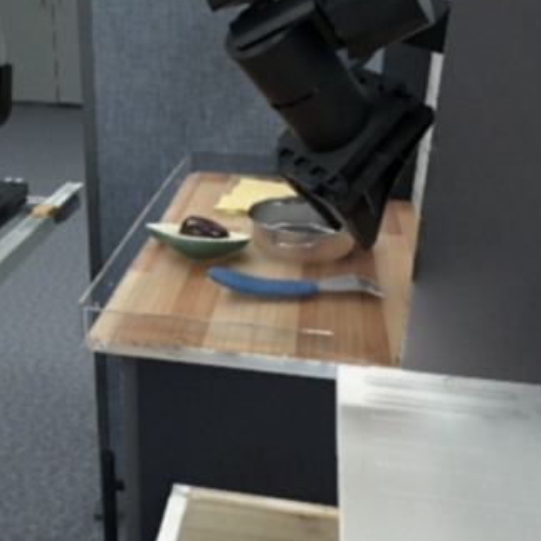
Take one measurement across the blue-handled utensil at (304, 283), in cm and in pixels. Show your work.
Physical span ~ 13.1 cm
Edges: (212, 279), (382, 288)
Span in pixels = sqrt((382 - 212)**2 + (288 - 279)**2) = 170 px
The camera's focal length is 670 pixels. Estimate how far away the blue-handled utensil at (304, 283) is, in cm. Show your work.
Distance from the camera = focal length * physical span / span in pixels = 670 * 13.1 / 170 = 51.6 cm
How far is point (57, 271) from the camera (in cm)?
195.8
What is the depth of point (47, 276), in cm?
192.6
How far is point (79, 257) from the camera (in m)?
2.049
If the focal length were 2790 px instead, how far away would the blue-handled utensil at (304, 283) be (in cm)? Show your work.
Distance from the camera = focal length * physical span / span in pixels = 2790 * 13.1 / 170 = 215.0 cm
